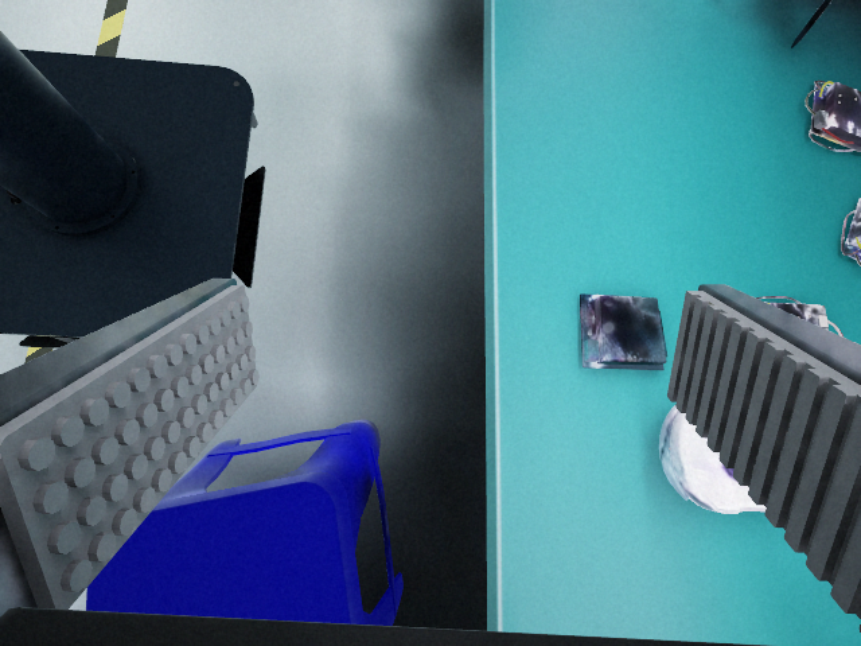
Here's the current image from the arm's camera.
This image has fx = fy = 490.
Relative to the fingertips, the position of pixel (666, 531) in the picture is lower.
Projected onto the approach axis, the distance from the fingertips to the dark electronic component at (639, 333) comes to 20.5 centimetres.
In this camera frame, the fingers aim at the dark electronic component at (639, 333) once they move down.
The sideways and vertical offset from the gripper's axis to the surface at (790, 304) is 22.8 centimetres right and 6.7 centimetres down.
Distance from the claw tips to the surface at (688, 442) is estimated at 23.2 centimetres.
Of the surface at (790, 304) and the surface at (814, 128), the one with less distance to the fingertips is the surface at (790, 304).
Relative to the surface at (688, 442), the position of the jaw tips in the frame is higher.
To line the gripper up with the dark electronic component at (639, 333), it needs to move 11.9 centimetres right.
